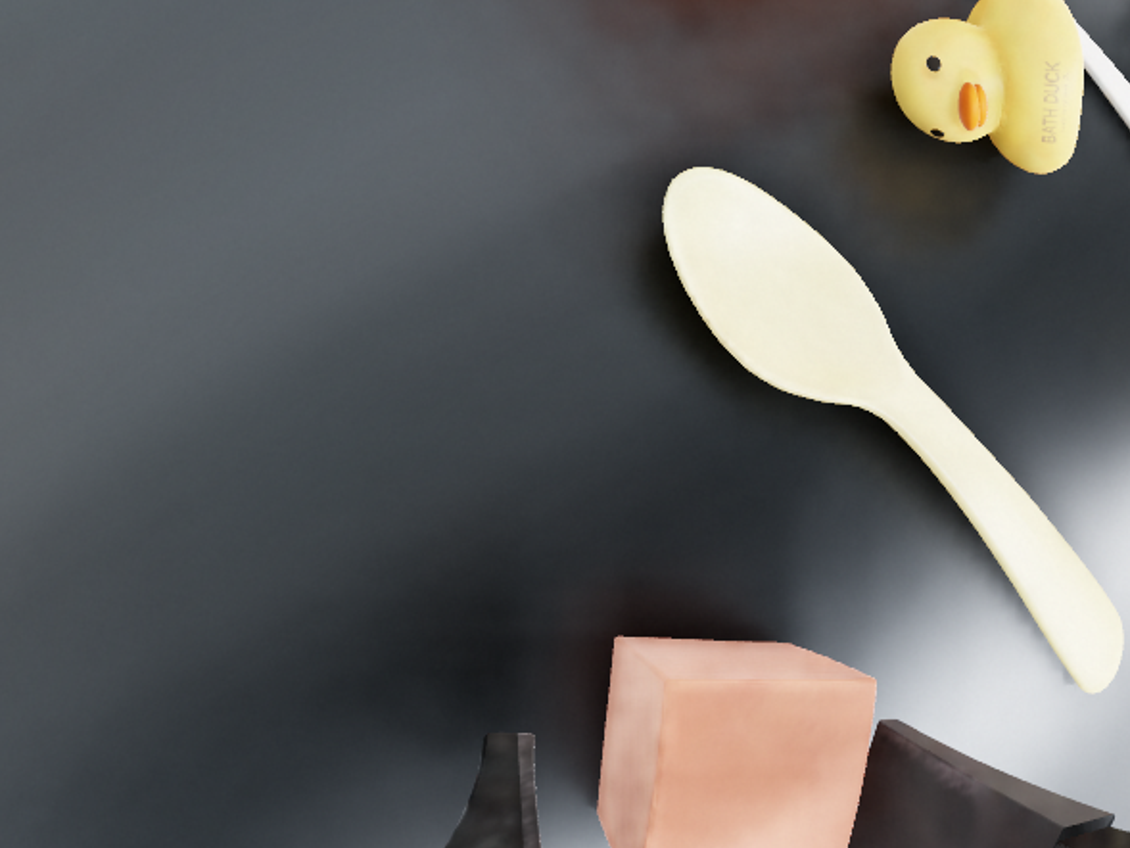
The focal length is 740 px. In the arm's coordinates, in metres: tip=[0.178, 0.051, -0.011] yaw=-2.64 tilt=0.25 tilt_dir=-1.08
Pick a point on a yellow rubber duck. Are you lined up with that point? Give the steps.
Yellow rubber duck: at (1019, 70)
Where the gripper would land: (668, 748)
Gap right in the picture ~ 0.063 m
Gap up in the picture ~ 0.134 m
Picture right, in the arm's axes = (cos(yaw), sin(yaw)) = (cos(-2.64), sin(-2.64)) = (-0.877, -0.481)
Picture up, in the arm's axes = (-sin(yaw), cos(yaw)) = (0.481, -0.877)
Move = gap right * picture right + gap up * picture up = 0.063 * (-0.877, -0.481) + 0.134 * (0.481, -0.877) = (0.009, -0.148) m
Goal = tip + move = (0.178, 0.051) + (0.009, -0.148) = (0.187, -0.097) m
Distance to move = sqrt(0.009**2 + (-0.148)**2) = 0.148 m
Lined up (within 0.02 m)? 0.148 >= 0.02, so no
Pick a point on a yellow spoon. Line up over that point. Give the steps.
Yellow spoon: at (814, 298)
Where the gripper would land: (668, 748)
Gap right in the picture ~ 0.024 m
Gap up in the picture ~ 0.086 m
Picture right, in the arm's axes = (cos(yaw), sin(yaw)) = (cos(-2.64), sin(-2.64)) = (-0.877, -0.481)
Picture up, in the arm's axes = (-sin(yaw), cos(yaw)) = (0.481, -0.877)
Move = gap right * picture right + gap up * picture up = 0.024 * (-0.877, -0.481) + 0.086 * (0.481, -0.877) = (0.020, -0.087) m
Goal = tip + move = (0.178, 0.051) + (0.020, -0.087) = (0.198, -0.036) m
Distance to move = sqrt(0.020**2 + (-0.087)**2) = 0.089 m
Lined up before the move (within 0.02 m)? 0.089 >= 0.02, so no
